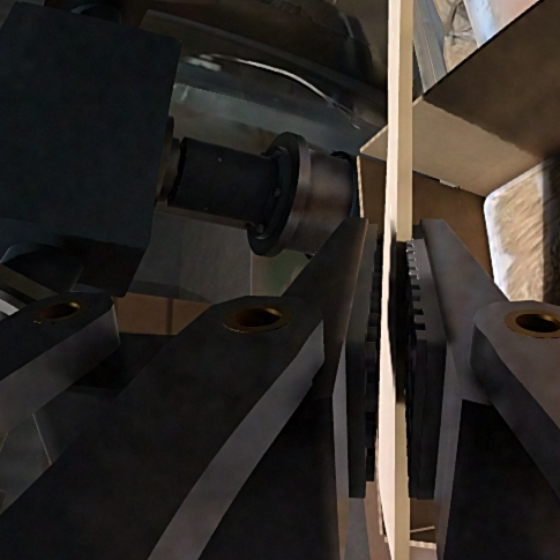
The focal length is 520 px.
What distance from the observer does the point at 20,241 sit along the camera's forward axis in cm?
46.9

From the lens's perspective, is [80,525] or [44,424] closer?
[80,525]

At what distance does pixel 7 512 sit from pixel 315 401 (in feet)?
0.080

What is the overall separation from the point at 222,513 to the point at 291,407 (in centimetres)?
1.1

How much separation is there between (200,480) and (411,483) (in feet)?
0.130

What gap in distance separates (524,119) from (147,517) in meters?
0.340

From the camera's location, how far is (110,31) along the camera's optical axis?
0.542 metres

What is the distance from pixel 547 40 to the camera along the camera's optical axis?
232mm

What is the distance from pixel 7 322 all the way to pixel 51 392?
11 millimetres

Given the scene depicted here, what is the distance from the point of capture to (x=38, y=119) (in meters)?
0.470

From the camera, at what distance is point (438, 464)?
53 millimetres

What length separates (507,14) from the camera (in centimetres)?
52.6

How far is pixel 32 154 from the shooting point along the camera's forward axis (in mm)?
456

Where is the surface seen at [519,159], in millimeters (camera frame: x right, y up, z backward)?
(171, 90, -343)

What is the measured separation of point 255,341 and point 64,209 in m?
0.464

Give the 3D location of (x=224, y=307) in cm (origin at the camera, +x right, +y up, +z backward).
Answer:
(-0.5, -0.2, -4.7)

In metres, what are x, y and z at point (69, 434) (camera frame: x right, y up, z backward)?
(-0.021, -0.014, -0.046)

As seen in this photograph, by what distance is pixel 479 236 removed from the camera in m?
0.378

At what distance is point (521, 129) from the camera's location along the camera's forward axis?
309 millimetres
